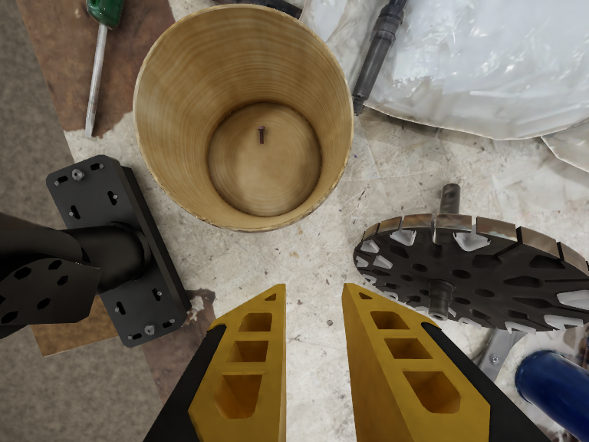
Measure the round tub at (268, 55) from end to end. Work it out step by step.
Real size ≈ 14.9 cm
Endpoints: (243, 4), (243, 232)
Size in the image = 232 - 4 = 228 px
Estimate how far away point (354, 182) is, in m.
0.239
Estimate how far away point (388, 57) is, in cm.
19.1
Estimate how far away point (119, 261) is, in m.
0.172
